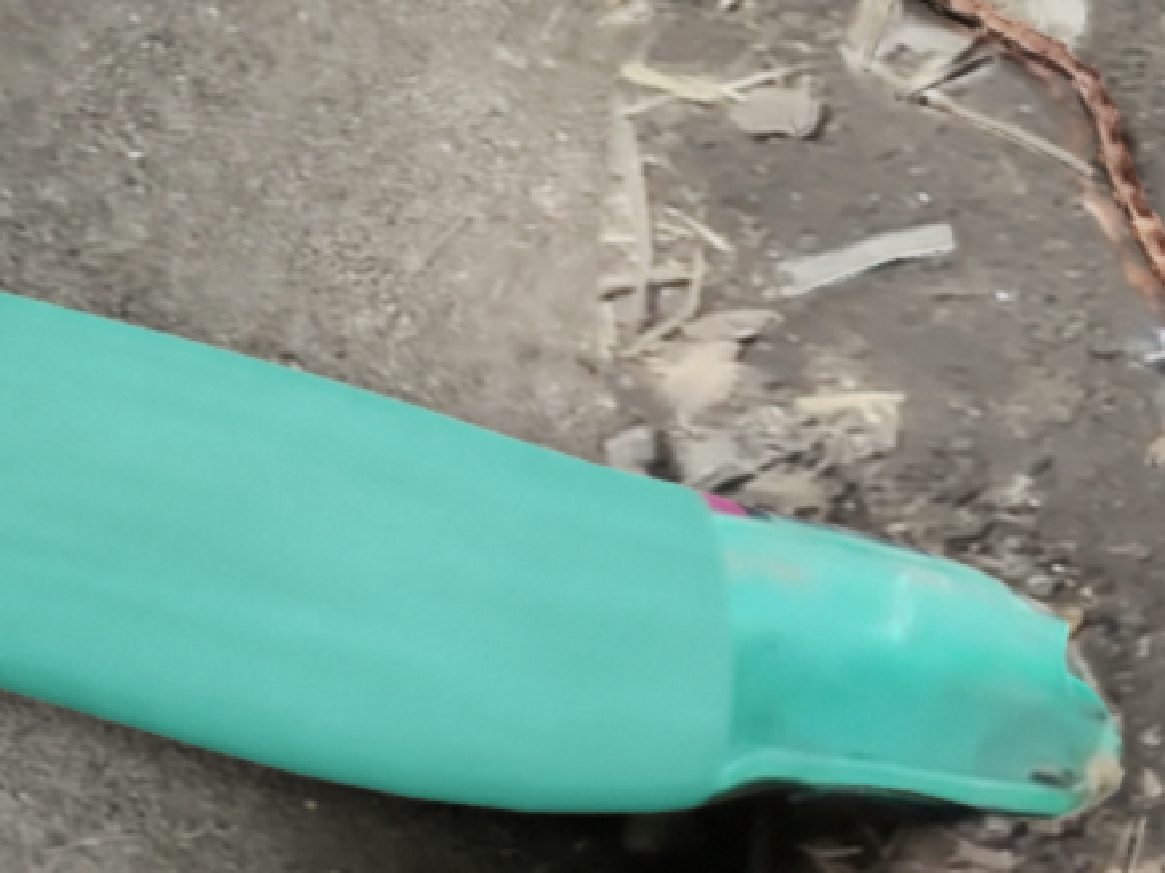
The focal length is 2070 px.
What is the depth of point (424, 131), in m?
0.675
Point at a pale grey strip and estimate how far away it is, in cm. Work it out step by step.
Pixel: (804, 283)
Endpoints: (777, 286), (951, 229)
Size in pixels = sqrt((951 - 777)^2 + (286 - 229)^2) = 183 px
True size: about 5.8 cm
Distance = focal length * true size / size in pixels = 2070 * 5.8 / 183 = 65.6 cm
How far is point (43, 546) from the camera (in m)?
0.602
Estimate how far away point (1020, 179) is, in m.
0.658
